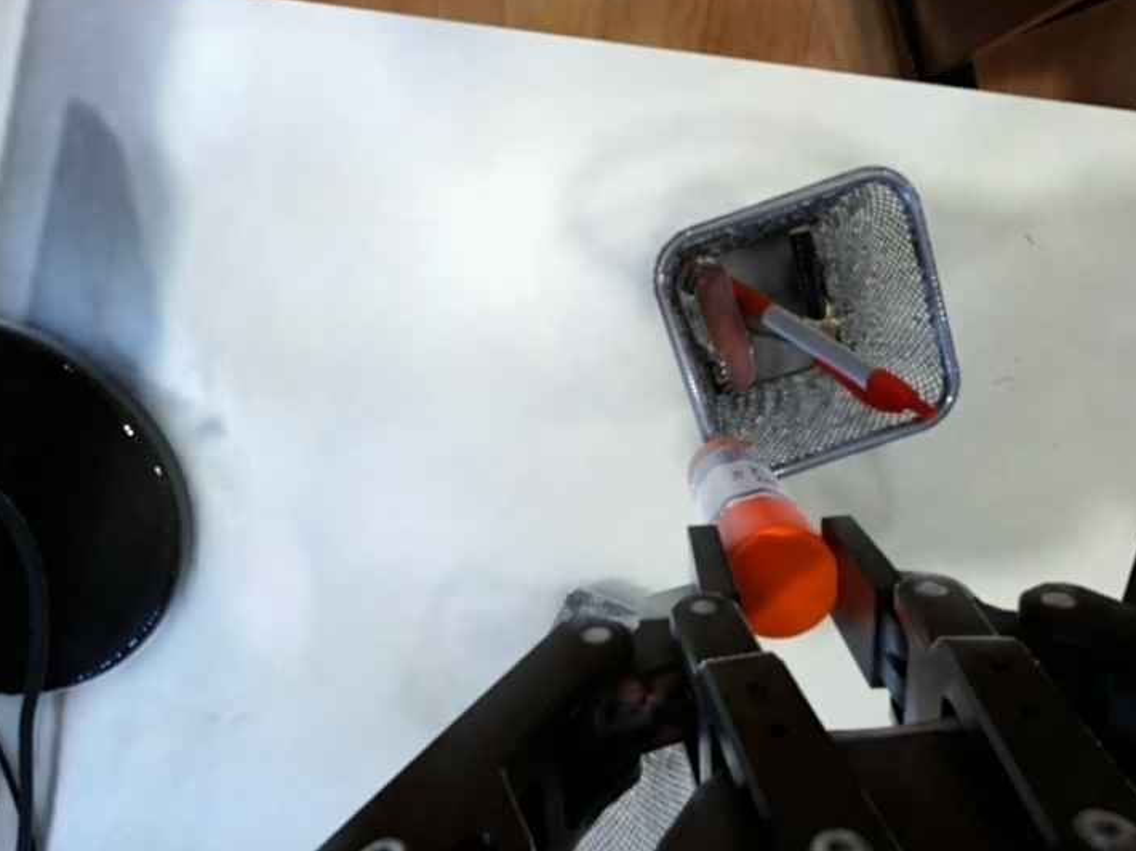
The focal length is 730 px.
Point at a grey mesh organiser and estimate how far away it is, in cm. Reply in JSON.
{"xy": [765, 255], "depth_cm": 36.3}
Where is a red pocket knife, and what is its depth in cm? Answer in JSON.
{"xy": [730, 362], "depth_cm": 34.1}
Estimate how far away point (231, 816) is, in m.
0.445
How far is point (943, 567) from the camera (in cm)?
41.7
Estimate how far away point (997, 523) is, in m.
0.411
